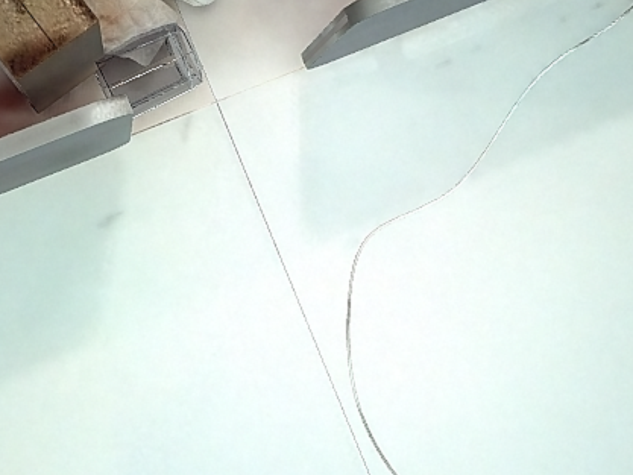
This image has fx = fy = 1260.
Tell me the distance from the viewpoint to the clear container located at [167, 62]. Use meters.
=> about 1.28 meters
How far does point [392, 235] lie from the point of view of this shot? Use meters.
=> about 1.40 meters
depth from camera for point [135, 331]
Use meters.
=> about 1.35 meters
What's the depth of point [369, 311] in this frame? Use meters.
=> about 1.39 meters
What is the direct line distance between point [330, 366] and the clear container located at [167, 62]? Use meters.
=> about 0.37 meters
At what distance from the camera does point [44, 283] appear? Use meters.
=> about 1.34 meters
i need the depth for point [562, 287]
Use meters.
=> about 1.43 meters
